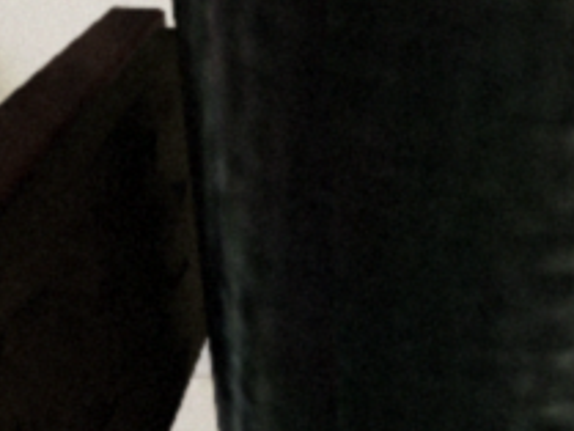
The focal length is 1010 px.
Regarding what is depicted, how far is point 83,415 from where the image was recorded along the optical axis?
52mm

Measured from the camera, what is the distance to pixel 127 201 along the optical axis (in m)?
0.056

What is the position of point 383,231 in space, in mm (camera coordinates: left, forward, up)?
(-5, 48, -1)

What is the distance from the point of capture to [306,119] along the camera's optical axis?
0.048m

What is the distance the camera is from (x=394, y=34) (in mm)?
44

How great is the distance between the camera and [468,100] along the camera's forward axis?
44 mm

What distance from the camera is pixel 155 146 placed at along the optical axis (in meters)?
0.060

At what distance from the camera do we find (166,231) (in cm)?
6.3

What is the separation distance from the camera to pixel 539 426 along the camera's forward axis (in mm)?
52

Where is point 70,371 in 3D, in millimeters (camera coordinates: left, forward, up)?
(10, 49, -7)

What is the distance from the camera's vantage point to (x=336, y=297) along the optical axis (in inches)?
2.03
